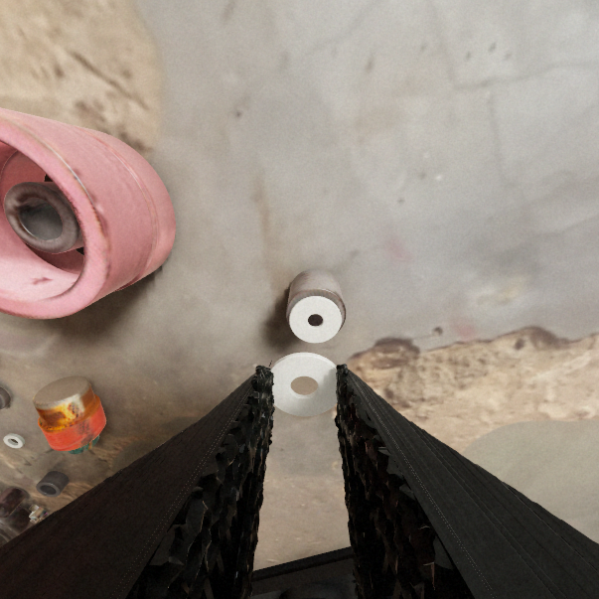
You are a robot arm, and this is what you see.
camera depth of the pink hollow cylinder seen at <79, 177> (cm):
8.4
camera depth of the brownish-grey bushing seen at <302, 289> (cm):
11.9
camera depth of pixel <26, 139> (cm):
7.9
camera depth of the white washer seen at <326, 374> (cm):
8.5
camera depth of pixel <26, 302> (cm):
10.2
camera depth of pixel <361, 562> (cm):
5.5
